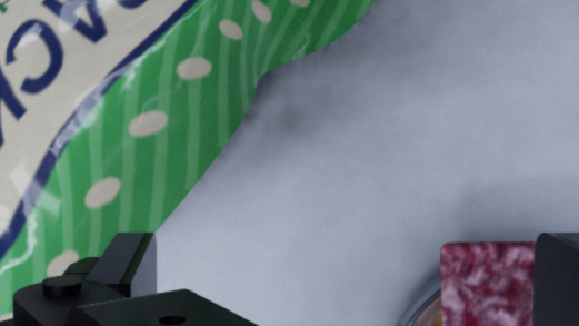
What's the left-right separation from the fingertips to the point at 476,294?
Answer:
0.037 m to the right
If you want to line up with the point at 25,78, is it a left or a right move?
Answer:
left
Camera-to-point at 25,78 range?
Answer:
around 0.167 m
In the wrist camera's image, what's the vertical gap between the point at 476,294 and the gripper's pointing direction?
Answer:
0.013 m down
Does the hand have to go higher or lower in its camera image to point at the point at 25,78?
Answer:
up
